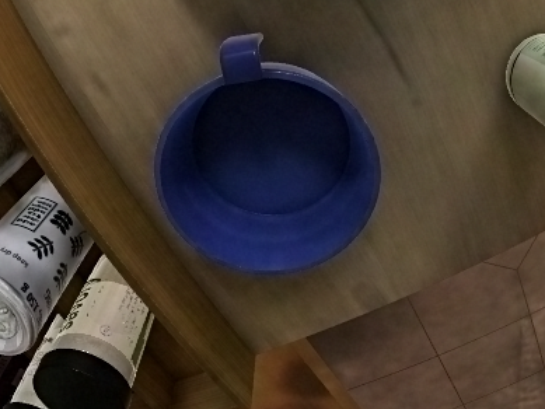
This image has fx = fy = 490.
The blue container at column 306, row 182 and the white shaker can at column 37, row 262: which is further from the camera? Tell me briefly.
Answer: The blue container.
Tell me how far into the scene the spice bottle at column 116, row 310 sits, measured from the camera. I need it in centimeters. Tell me briefly.
Answer: Somewhere near 25.0 cm.
Depth reading at the spot at column 505, row 3? I need it in centimeters. Tell me briefly.
Answer: It's roughly 22.4 cm from the lens.
How far is the blue container at column 306, row 182 to the white shaker can at column 37, row 262? I need it in centimeters. Tell me briefly.
Answer: Close to 15.2 cm.
Given 100 cm, is the spot at column 350, row 356 nearer the camera than that? Write 1 for yes and 0 for no.
Answer: 0
